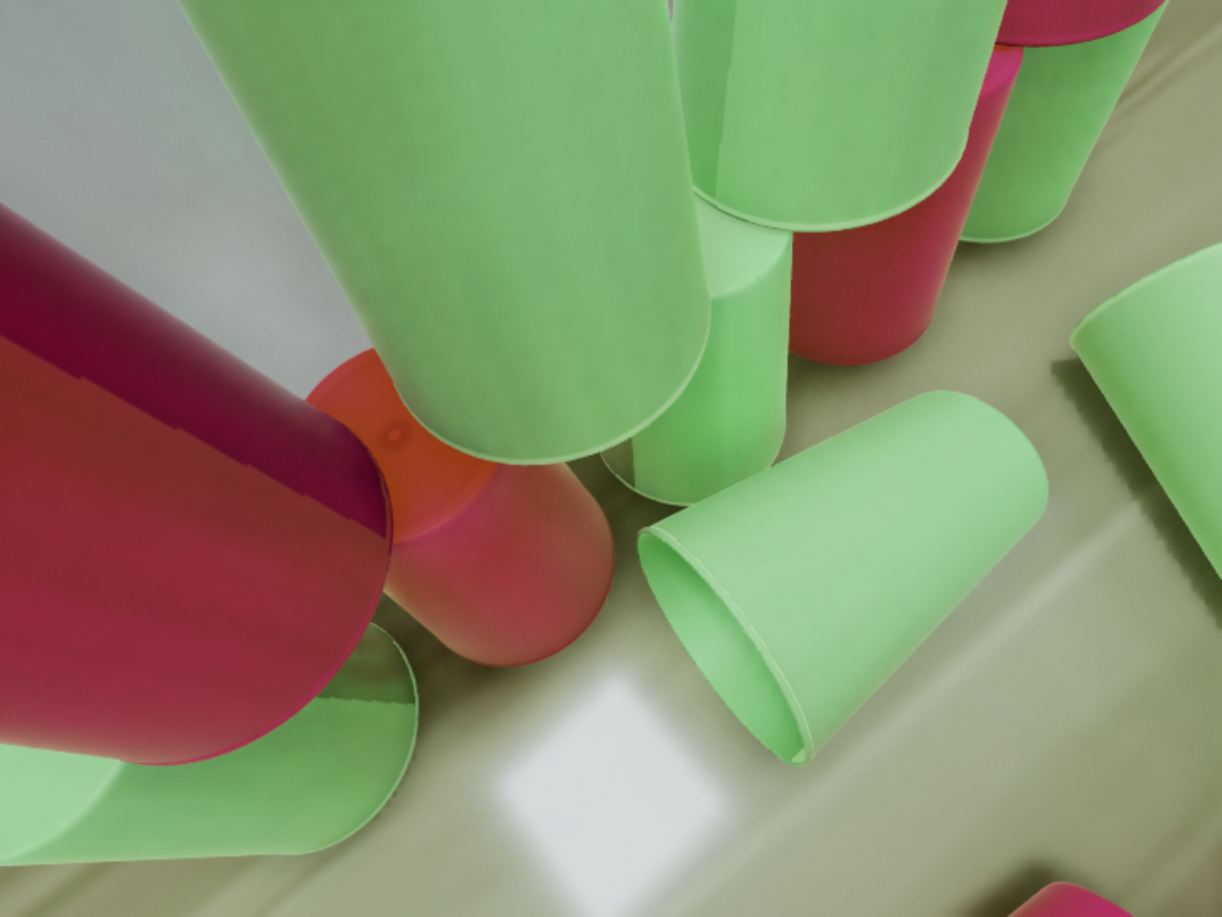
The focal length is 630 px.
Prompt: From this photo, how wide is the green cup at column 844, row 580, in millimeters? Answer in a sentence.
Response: It measures about 48 mm.

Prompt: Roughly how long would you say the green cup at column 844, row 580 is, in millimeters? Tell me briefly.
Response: Approximately 96 mm.

